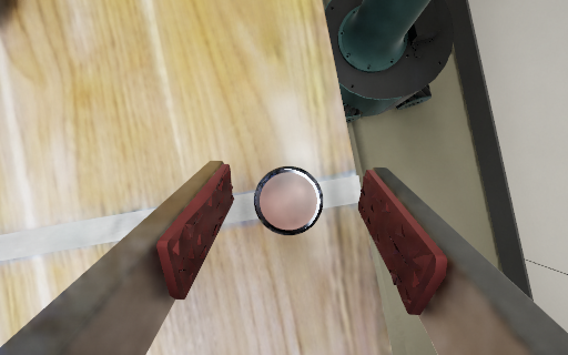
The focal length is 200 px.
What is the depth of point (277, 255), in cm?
13.2
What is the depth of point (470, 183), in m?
0.998
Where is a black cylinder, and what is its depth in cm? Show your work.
Pixel: (290, 203)
Edges: (254, 200), (322, 200)
Apparent size = 322 − 254 = 68 px
Physical size ≈ 1.8 cm
Depth = focal length × physical size / apparent size = 200 × 1.8 / 68 = 5.3 cm
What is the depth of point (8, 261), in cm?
13.7
